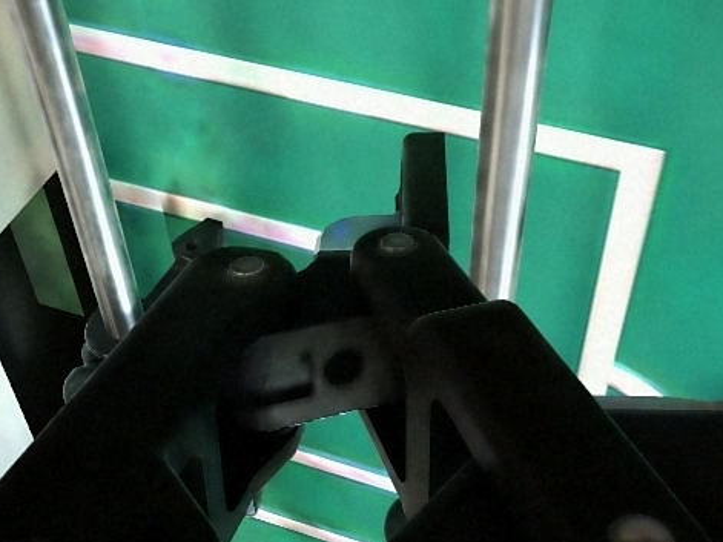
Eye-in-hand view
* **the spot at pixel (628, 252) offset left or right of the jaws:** right by 5.1 centimeters
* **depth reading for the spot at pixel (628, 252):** 38.5 centimeters
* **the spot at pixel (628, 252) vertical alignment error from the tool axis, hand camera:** down by 12.0 centimeters
